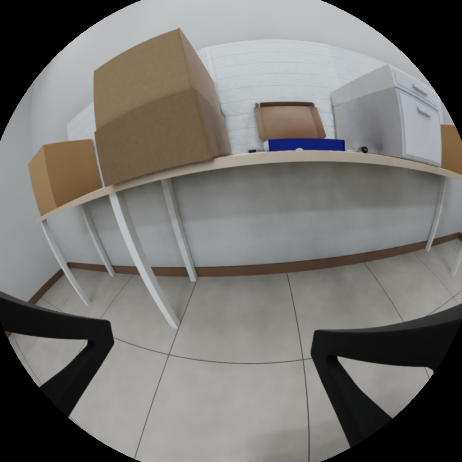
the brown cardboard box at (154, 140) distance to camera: 0.33 metres
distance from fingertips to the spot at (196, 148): 0.37 metres
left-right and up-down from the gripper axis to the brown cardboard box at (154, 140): 0.17 metres to the left / 0.29 metres up
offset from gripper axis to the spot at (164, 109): 0.14 metres to the left / 0.35 metres up
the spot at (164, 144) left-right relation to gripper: left
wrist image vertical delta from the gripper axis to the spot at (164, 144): 0.28 metres up
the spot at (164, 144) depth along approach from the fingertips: 0.25 metres
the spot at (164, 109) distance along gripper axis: 0.20 metres
